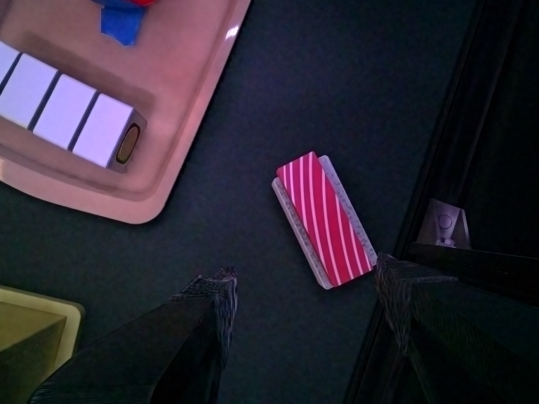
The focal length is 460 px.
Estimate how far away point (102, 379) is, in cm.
7.5
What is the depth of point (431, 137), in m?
0.299
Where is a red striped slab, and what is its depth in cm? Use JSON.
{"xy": [338, 251], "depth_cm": 25.7}
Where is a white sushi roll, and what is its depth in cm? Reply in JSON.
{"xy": [115, 137], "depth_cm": 24.8}
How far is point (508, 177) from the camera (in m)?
0.236
